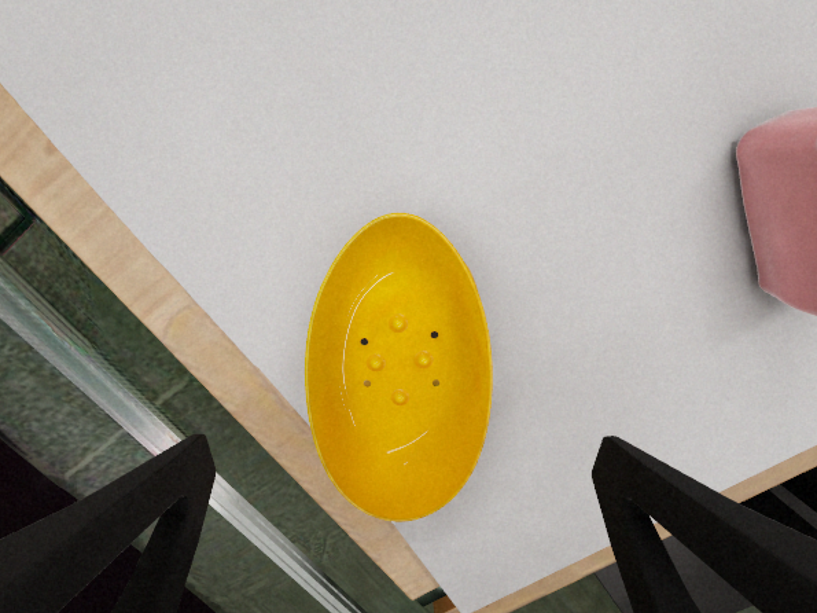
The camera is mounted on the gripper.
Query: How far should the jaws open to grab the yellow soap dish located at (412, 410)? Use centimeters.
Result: 7.2 centimeters
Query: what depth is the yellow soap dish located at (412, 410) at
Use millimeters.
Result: 207 millimeters
